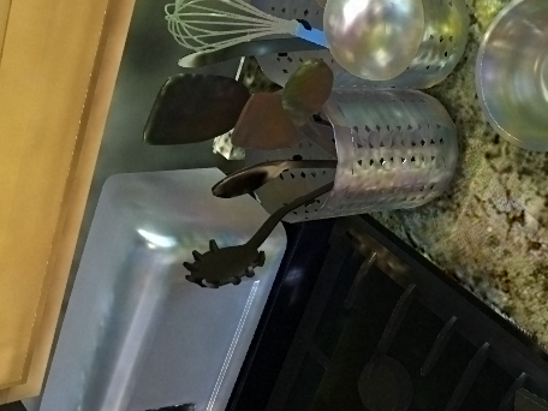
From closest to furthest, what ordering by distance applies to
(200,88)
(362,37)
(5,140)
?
(5,140), (362,37), (200,88)

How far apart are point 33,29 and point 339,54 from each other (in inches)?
12.82

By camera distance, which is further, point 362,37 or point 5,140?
point 362,37

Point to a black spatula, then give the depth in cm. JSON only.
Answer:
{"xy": [207, 101], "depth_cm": 78.4}

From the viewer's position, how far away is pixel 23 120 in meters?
0.45

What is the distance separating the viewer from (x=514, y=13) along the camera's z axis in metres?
0.81

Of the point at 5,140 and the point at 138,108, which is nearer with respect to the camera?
the point at 5,140

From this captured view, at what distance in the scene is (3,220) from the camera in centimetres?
47.0

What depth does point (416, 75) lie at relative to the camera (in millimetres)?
873

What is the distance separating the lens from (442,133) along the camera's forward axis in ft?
2.92

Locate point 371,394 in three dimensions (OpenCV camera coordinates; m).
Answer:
(0.109, 0.210, 1.005)

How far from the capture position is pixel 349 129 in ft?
2.62

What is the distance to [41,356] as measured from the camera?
567 millimetres

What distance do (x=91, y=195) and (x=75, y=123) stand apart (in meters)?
0.49

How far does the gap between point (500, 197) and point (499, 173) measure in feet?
0.07

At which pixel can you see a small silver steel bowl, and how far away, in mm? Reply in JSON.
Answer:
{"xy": [543, 37], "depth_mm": 829}

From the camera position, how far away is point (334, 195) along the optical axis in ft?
2.63

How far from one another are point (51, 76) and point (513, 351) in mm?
561

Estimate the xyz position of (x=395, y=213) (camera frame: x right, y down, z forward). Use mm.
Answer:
(130, 8, 973)
